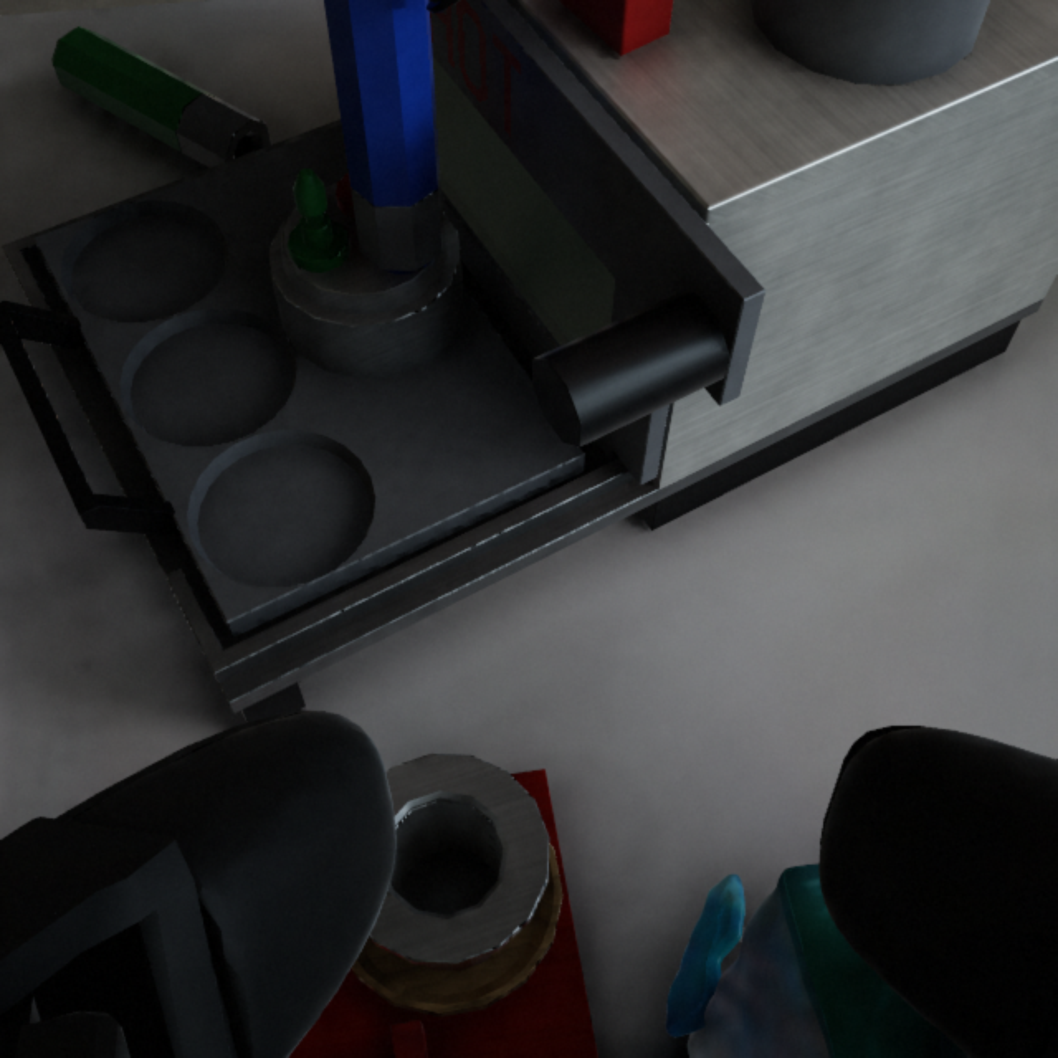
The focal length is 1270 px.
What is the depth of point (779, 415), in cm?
31.2
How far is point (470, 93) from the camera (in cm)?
28.8
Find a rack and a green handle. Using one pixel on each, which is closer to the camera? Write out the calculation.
Rack: pixel (280, 405), depth ≈ 31.5 cm
Green handle: pixel (215, 121), depth ≈ 38.1 cm
Comparison: 31.5 < 38.1
Closer to the camera: rack
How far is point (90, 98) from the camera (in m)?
0.404
